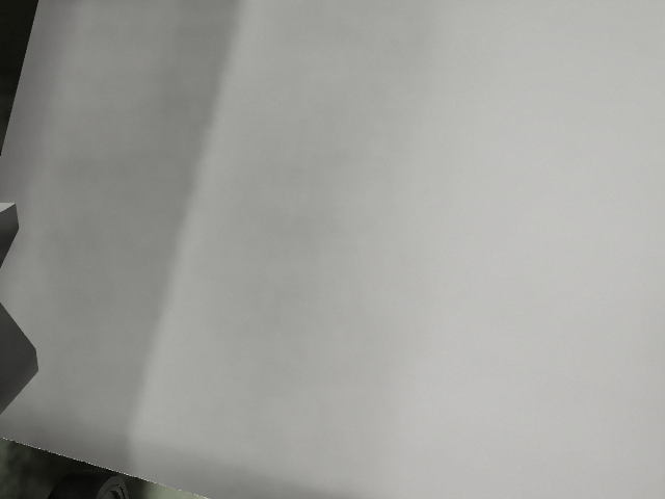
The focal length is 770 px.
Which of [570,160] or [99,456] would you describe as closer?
[570,160]

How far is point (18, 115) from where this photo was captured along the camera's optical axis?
15.42 inches

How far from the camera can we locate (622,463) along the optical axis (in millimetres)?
368

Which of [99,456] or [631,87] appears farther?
[99,456]

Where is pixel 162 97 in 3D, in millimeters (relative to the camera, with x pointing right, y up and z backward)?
(-83, 75, -379)

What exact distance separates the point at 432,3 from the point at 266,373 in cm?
19.6

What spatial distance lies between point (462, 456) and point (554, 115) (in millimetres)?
169

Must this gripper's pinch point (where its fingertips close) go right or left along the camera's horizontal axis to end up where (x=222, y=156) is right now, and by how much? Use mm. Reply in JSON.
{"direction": "left", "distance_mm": 57}

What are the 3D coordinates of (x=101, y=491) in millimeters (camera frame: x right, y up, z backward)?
(-220, -230, -735)

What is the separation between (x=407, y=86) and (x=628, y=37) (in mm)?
105

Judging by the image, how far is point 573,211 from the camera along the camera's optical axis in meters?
0.367

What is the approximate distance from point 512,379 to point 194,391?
0.155m

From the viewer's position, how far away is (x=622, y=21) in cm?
36.3

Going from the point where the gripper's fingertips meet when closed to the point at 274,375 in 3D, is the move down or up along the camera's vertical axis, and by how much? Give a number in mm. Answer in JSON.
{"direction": "down", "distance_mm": 61}

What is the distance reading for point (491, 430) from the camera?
37.2 centimetres

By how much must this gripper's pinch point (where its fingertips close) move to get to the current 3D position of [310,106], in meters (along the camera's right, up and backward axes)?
(-0.014, 0.070, -0.272)

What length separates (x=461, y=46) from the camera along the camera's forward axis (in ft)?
1.208

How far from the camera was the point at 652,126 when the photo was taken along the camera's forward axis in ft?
1.191

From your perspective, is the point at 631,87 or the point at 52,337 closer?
the point at 631,87

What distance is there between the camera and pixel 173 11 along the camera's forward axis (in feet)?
1.239

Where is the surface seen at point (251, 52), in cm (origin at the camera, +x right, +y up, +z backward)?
(-3.9, 9.6, -37.6)

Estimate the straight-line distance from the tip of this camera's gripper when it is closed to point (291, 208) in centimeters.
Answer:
27.6

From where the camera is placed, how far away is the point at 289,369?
0.379m

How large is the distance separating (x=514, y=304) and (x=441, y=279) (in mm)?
37

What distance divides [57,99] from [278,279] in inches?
5.58
